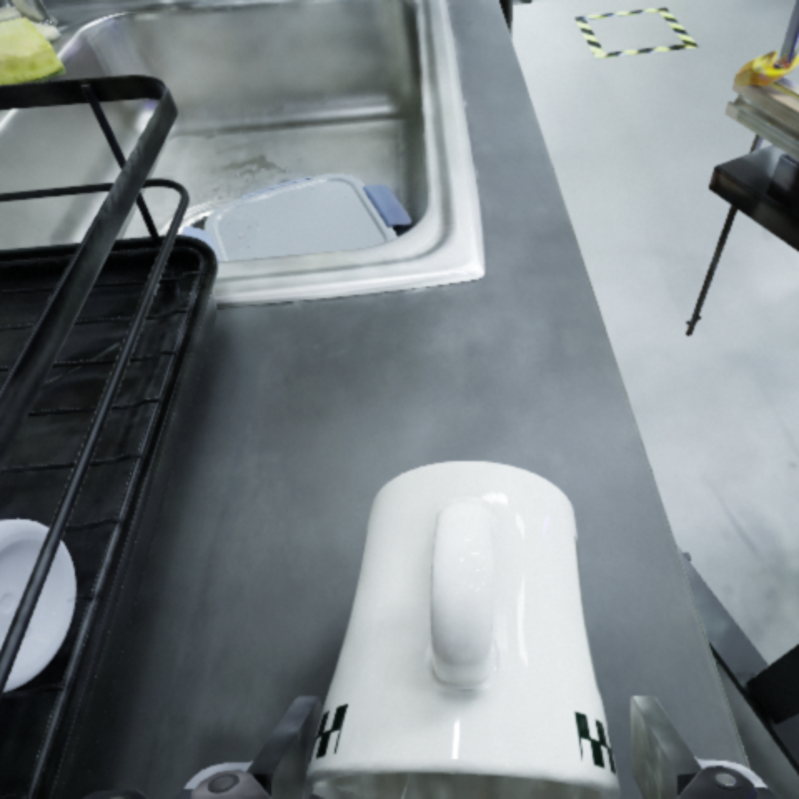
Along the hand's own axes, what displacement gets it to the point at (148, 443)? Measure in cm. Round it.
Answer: It's 13 cm left, 8 cm up and 5 cm forward.
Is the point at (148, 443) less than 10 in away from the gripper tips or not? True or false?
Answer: True
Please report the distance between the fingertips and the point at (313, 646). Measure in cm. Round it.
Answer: Roughly 8 cm.
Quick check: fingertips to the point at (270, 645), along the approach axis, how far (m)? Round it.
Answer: 0.05 m from the fingertips.
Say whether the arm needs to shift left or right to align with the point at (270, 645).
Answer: Pretty sure it's left.
